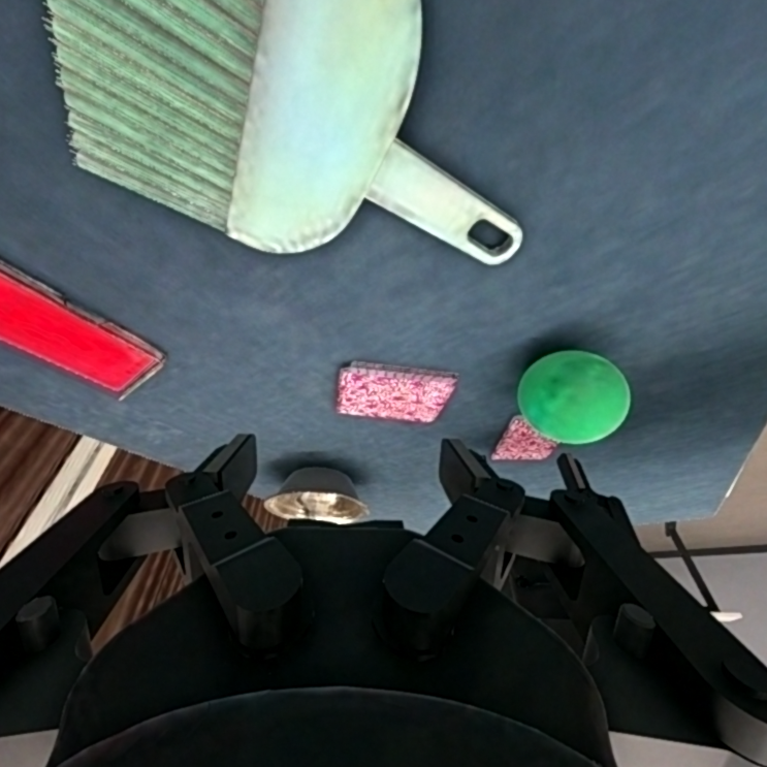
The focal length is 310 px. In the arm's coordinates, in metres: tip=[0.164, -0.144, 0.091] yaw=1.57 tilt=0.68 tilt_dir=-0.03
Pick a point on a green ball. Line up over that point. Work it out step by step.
Green ball: at (586, 394)
Where the gripper would land: (356, 319)
Gap right in the image ≈ 0.139 m
Gap up in the image ≈ -0.007 m
Image right, in the arm's axes = (cos(yaw), sin(yaw)) = (cos(1.57), sin(1.57)) = (0.001, 1.000)
Image up, in the arm's axes = (-sin(yaw), cos(yaw)) = (-1.000, 0.001)
Move = gap right × image right + gap up × image up = 0.139 × (0.001, 1.000) + (-0.007) × (-1.000, 0.001) = (0.007, 0.139) m
New position = tip + move = (0.164, -0.144) + (0.007, 0.139) = (0.171, -0.005) m
Length of the move = √(0.007² + 0.139²) = 0.139 m
Already lined up (within 0.02 m)? 0.139 ≥ 0.02, so no
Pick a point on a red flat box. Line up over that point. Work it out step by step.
Red flat box: at (118, 365)
Where the gripper would land: (356, 319)
Gap right in the image ≈ -0.183 m
Gap up in the image ≈ -0.050 m
Image right, in the arm's axes = (cos(yaw), sin(yaw)) = (cos(1.57), sin(1.57)) = (0.001, 1.000)
Image up, in the arm's axes = (-sin(yaw), cos(yaw)) = (-1.000, 0.001)
Move = gap right × image right + gap up × image up = -0.183 × (0.001, 1.000) + (-0.050) × (-1.000, 0.001) = (0.050, -0.183) m
New position = tip + move = (0.164, -0.144) + (0.050, -0.183) = (0.214, -0.327) m
Length of the move = √(0.050² + (-0.183)²) = 0.190 m
Already lined up (within 0.02 m)? 0.190 ≥ 0.02, so no
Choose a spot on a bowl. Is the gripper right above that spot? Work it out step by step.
Bowl: at (296, 497)
Where the gripper would land: (356, 319)
Gap right in the image ≈ -0.075 m
Gap up in the image ≈ -0.317 m
Image right, in the arm's axes = (cos(yaw), sin(yaw)) = (cos(1.57), sin(1.57)) = (0.001, 1.000)
Image up, in the arm's axes = (-sin(yaw), cos(yaw)) = (-1.000, 0.001)
Move = gap right × image right + gap up × image up = -0.075 × (0.001, 1.000) + (-0.317) × (-1.000, 0.001) = (0.317, -0.075) m
New position = tip + move = (0.164, -0.144) + (0.317, -0.075) = (0.481, -0.219) m
Length of the move = √(0.317² + (-0.075)²) = 0.326 m
Lined up (within 0.02 m)? 0.326 ≥ 0.02, so no
